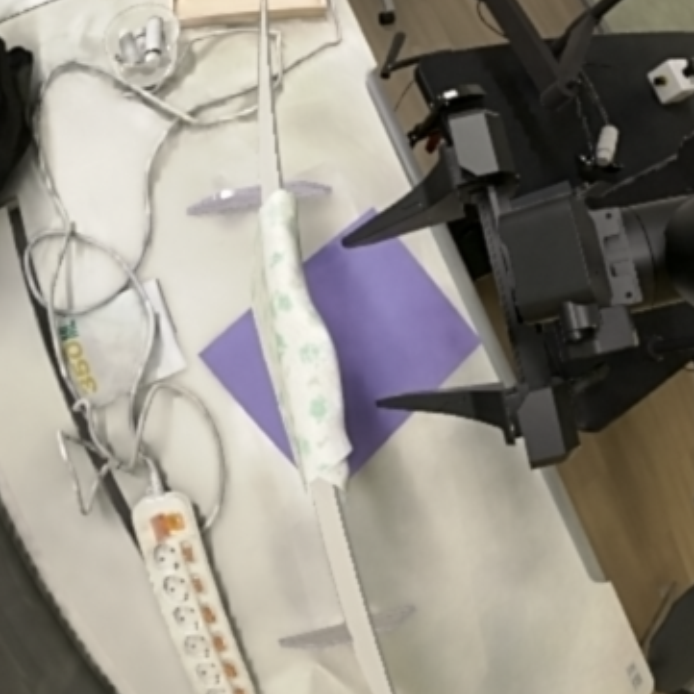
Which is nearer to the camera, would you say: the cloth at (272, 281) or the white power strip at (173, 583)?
cloth
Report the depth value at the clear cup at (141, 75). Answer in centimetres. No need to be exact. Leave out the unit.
67
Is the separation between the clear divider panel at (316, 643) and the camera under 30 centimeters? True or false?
False.
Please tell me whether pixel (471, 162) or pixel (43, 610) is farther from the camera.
pixel (43, 610)
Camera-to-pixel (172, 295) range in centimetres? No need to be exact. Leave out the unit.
69
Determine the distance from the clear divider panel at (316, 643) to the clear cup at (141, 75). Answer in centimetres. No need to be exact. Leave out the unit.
81
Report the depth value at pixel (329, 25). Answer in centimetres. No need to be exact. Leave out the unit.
78
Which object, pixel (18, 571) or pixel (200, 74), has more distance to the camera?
pixel (200, 74)
